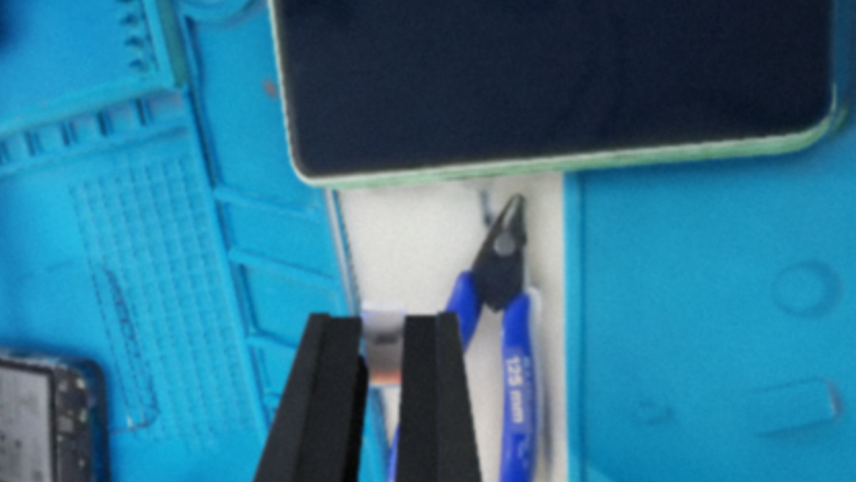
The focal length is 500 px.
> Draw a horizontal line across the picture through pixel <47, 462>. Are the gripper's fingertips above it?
yes
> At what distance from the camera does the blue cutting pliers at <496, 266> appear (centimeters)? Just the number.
17.7
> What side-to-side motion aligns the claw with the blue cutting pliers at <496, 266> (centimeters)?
right 3.4
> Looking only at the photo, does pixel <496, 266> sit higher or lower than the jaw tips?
higher
